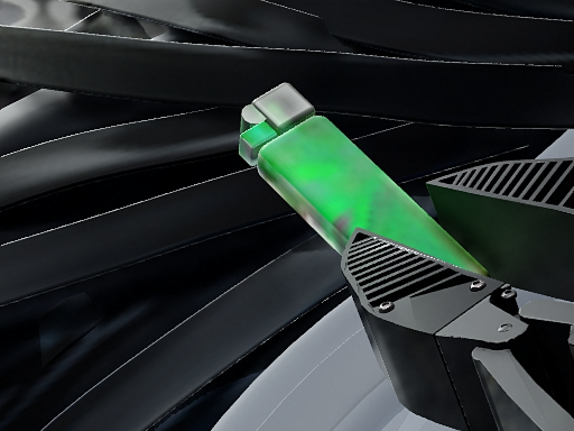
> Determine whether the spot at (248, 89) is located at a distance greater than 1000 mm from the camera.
no
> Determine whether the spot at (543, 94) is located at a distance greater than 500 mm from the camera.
yes
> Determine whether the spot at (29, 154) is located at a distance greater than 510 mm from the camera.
yes
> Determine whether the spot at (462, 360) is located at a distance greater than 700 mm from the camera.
no
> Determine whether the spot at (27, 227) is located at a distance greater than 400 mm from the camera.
yes
